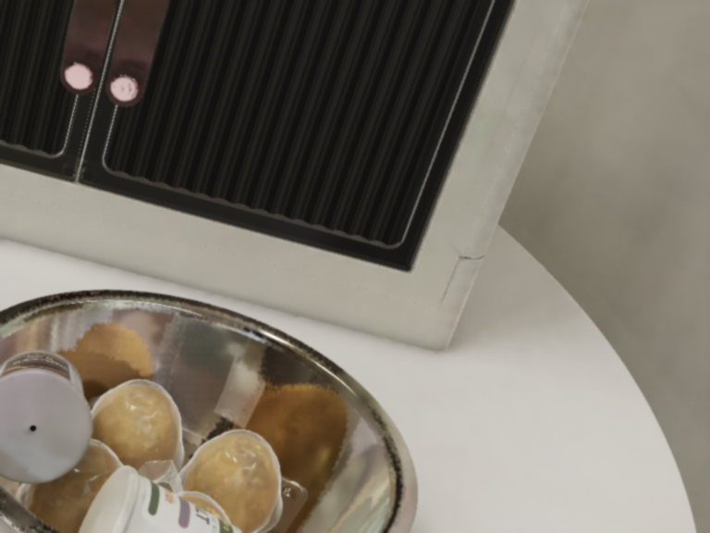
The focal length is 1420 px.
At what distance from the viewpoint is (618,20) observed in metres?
1.036

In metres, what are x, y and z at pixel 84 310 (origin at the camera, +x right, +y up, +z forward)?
(-0.121, -0.020, 0.640)

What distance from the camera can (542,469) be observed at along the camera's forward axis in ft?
2.553

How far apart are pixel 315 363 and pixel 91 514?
151mm

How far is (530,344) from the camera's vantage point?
0.893 m

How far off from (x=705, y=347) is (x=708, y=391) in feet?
0.126

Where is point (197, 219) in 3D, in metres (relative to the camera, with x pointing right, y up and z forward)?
(-0.089, 0.026, 0.802)

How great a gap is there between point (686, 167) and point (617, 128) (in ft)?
0.194

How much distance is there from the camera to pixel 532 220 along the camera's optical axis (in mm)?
1117

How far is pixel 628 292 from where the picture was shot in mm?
1112

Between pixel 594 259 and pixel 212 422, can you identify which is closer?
pixel 212 422

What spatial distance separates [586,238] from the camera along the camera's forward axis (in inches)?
43.58

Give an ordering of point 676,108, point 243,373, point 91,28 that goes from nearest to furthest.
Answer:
point 243,373
point 91,28
point 676,108

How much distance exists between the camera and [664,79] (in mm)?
1041

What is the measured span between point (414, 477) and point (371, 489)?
22 mm

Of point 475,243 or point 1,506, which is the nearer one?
point 1,506

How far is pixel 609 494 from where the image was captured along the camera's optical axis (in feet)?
2.553

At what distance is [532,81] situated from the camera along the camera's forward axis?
765mm

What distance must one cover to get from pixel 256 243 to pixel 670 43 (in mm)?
389

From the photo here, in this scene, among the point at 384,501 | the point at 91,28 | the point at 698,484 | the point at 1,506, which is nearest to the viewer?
the point at 1,506

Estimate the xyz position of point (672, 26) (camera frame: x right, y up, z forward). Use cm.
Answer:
(22.8, 17.3, 102.5)

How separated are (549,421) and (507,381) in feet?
0.126
